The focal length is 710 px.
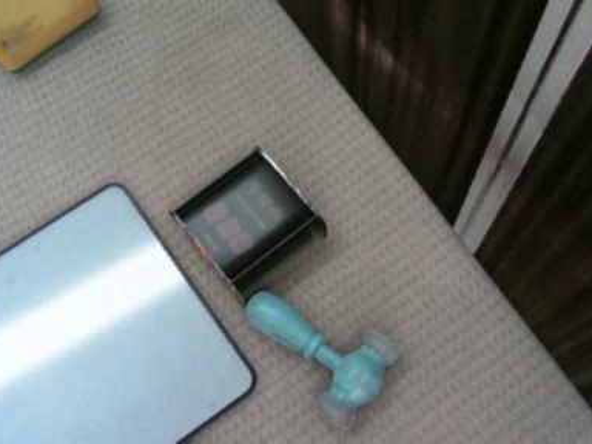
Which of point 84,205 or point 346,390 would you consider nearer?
point 346,390

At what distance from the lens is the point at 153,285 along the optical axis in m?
0.604

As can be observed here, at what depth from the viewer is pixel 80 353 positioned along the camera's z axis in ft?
1.928

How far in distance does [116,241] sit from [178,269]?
0.201 feet

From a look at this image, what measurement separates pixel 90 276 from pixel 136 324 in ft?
0.196

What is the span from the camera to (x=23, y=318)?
0.600 meters

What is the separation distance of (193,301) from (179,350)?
42mm

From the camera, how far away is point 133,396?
57.3 cm

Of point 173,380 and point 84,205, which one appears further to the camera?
point 84,205

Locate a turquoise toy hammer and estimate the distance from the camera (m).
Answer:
(292, 332), 0.560 m

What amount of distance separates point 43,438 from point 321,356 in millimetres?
228

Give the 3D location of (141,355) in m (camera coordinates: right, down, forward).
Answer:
(-0.126, 0.109, 0.584)

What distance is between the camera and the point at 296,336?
0.559 m

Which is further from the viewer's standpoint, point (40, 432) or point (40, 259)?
point (40, 259)

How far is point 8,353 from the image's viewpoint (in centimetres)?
59.1

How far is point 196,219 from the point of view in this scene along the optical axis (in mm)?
576

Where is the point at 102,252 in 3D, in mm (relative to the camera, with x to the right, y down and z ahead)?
(-166, 26, 617)

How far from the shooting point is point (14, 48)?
0.660m
